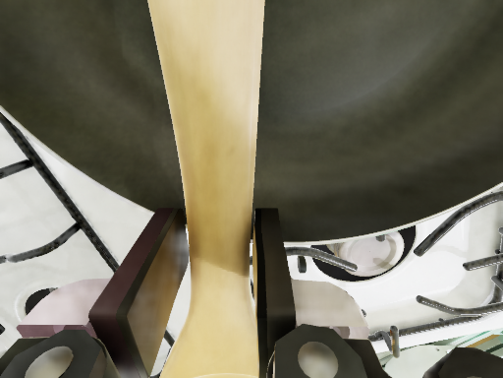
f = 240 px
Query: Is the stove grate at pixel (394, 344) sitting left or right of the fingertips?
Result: Right.
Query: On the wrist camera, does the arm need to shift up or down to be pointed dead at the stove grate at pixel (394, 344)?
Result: Down.
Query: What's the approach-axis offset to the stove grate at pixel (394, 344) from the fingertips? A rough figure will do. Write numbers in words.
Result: Seven centimetres.
